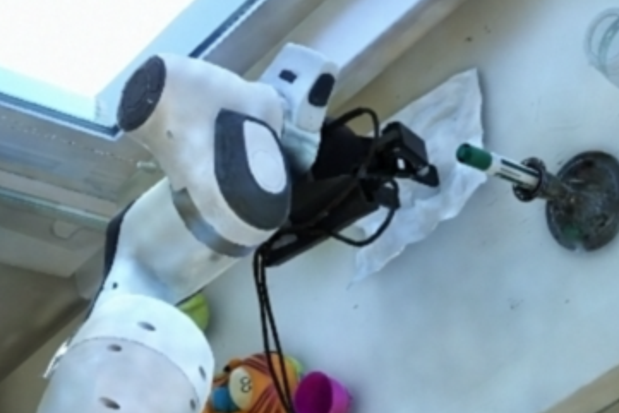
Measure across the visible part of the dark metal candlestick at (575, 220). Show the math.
Real span ≈ 8.9 cm
Edge pixels: (568, 161), (580, 253)
Span in the image = √((580 − 568)² + (253 − 161)²) = 93 px
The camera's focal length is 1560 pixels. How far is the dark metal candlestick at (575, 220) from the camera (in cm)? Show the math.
Distance = focal length × real span ÷ span in the image = 1560 × 8.9 ÷ 93 = 149.3 cm
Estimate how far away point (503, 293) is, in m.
1.488
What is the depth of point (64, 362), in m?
1.112
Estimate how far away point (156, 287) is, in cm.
133.7
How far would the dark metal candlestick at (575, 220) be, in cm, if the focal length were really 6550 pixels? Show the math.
Distance = focal length × real span ÷ span in the image = 6550 × 8.9 ÷ 93 = 626.8 cm
